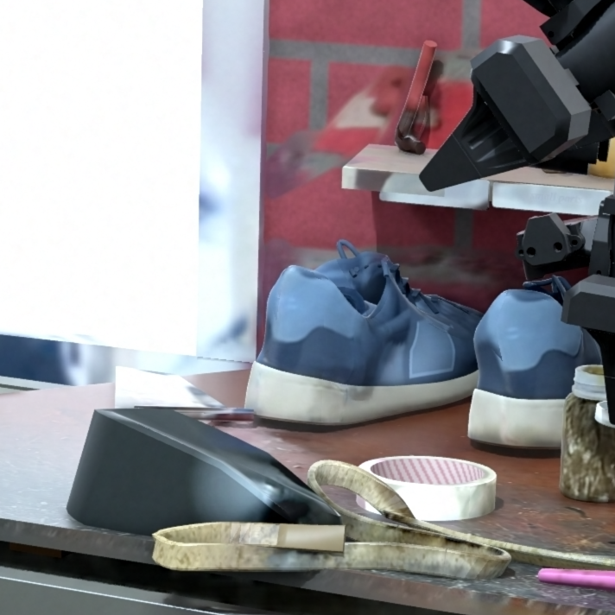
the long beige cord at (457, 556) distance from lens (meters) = 1.9
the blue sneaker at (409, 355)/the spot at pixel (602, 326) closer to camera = spot at pixel (602, 326)
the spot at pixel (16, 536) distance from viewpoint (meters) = 2.0
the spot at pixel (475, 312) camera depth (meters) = 2.5
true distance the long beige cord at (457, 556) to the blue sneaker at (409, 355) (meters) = 0.5
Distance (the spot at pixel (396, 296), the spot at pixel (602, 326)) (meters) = 0.5
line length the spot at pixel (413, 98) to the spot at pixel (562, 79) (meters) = 1.0
